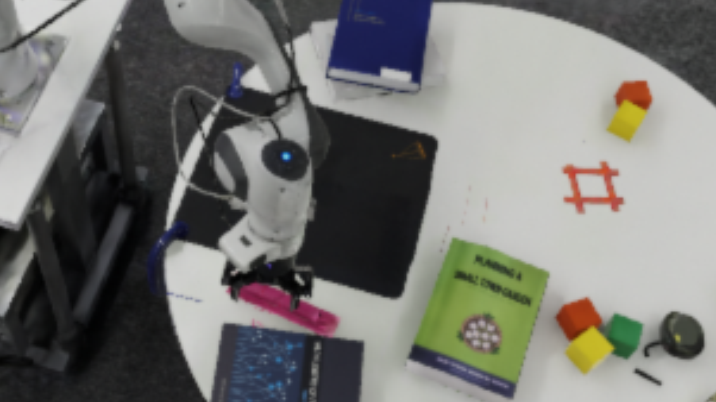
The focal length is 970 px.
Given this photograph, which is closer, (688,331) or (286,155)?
(286,155)

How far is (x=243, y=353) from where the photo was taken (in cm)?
157.2

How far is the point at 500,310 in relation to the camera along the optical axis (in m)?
1.675

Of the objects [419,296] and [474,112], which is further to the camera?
[474,112]

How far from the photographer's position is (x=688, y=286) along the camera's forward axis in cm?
180.1

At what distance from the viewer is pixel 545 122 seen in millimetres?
1965

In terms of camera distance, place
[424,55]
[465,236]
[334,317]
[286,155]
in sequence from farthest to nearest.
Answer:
[424,55]
[465,236]
[334,317]
[286,155]

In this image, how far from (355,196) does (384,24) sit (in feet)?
1.229

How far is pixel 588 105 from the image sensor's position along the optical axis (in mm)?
2001

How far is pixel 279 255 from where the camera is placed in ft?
4.717

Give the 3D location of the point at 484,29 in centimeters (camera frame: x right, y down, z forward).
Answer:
(26.7, -36.4, 208.0)

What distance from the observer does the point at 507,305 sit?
1.681m

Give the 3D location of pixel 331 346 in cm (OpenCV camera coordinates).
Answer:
(-4.3, 23.8, 159.8)

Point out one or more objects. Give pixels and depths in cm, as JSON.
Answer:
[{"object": "blue clamp", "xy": [158, 248], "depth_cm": 167.6}, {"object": "dark book", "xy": [317, 400], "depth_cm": 154.6}, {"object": "green book", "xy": [488, 353], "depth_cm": 163.0}, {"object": "blue book", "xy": [388, 60], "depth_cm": 190.1}]

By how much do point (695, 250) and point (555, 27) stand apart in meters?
0.568

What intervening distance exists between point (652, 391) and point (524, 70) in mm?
701

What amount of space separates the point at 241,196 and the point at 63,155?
0.737m

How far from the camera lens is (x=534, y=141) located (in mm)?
1936
